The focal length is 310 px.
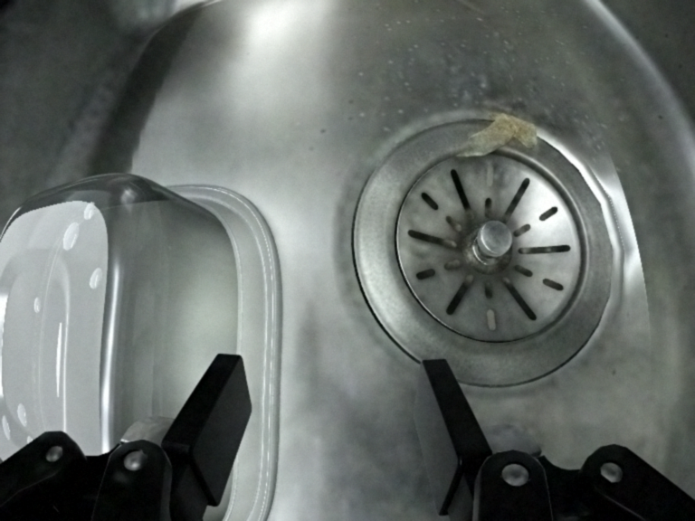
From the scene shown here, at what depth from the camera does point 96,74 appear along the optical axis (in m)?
0.165

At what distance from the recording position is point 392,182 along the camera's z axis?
124mm

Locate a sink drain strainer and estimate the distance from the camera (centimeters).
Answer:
(516, 242), 12.6 centimeters

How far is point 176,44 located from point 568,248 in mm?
296

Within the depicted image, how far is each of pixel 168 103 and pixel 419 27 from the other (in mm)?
161

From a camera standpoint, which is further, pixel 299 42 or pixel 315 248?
pixel 299 42

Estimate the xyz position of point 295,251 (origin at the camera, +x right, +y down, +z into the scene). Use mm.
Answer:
(-20, -3, 118)

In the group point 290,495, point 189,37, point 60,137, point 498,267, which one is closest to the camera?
point 290,495

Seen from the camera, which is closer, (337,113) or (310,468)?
(310,468)

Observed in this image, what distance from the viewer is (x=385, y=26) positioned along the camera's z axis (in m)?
0.145

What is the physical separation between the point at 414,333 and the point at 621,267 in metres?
0.097

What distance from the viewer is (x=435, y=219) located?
0.130 meters

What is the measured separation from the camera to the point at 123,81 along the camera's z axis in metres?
0.178

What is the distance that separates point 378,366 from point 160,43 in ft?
0.968

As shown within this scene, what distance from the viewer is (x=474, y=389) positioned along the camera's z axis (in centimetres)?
9.7

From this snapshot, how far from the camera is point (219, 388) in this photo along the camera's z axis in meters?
0.063

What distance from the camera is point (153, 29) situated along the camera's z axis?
0.196m

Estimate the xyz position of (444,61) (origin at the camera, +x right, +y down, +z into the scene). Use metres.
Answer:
(0.051, -0.104, 0.134)
